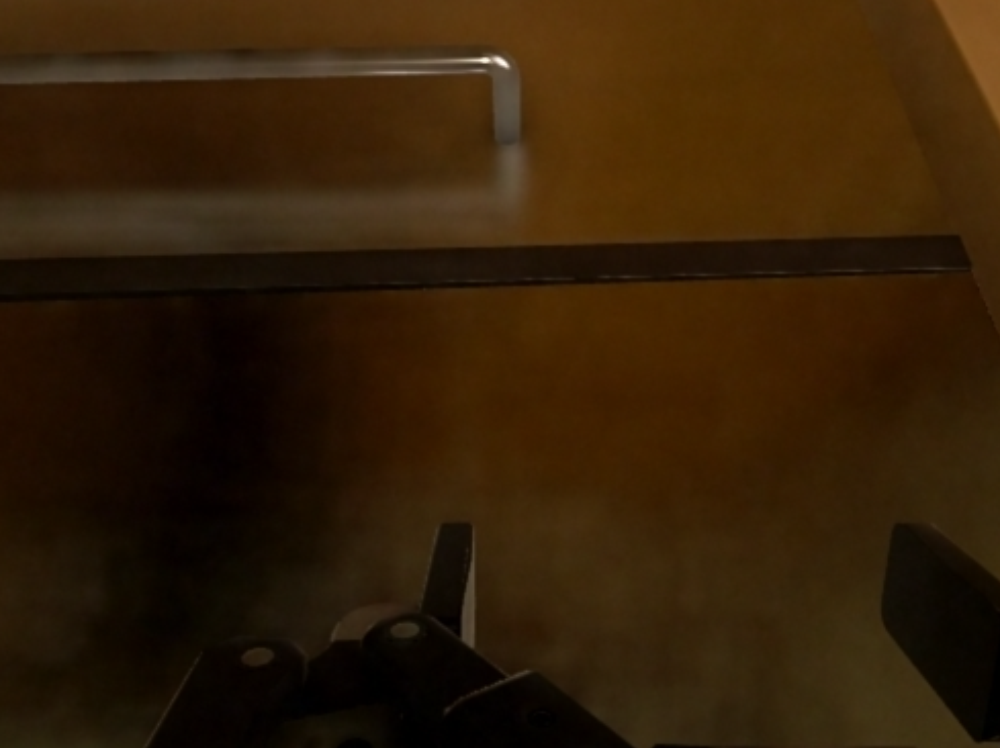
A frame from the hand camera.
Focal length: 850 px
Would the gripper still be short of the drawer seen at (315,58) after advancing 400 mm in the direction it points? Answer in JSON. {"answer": false}
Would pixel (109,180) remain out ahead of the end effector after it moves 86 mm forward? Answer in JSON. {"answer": true}
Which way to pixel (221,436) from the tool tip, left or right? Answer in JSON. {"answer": "left"}
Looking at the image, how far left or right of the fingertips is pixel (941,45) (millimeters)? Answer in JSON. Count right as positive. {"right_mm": 143}
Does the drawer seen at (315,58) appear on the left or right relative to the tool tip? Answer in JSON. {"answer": "left"}
